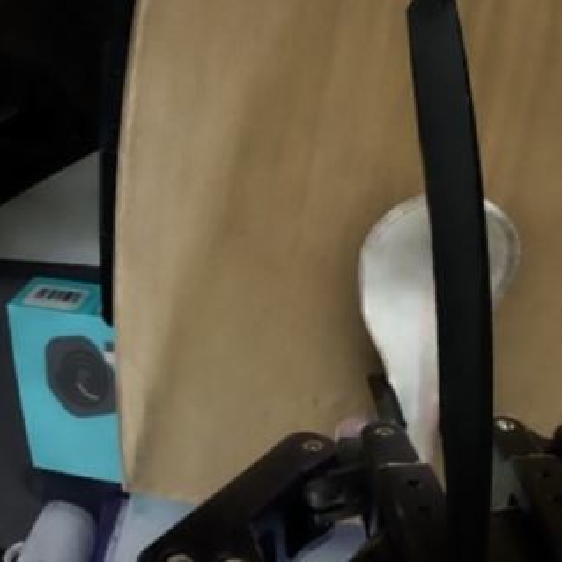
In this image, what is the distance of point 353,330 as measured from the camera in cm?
17.1

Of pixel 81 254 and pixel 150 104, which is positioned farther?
pixel 81 254

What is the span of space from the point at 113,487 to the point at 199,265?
0.377 meters

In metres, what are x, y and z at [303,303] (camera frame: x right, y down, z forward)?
(0.008, 0.008, 0.168)

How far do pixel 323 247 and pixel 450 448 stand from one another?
10.8cm

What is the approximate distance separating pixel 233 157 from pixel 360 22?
54mm

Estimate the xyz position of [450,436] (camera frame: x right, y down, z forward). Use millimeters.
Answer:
(20, 18, 56)

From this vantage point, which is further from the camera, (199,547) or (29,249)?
(29,249)

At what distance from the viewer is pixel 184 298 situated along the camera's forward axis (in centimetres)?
16.8

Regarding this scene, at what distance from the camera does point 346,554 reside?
0.287 metres

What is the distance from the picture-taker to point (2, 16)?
0.756m

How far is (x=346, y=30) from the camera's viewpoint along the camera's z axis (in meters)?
0.131

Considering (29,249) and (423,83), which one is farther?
(29,249)

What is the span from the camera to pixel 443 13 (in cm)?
5.5

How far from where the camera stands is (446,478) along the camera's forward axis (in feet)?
0.184

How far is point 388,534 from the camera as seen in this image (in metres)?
0.084

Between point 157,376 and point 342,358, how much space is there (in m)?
0.069
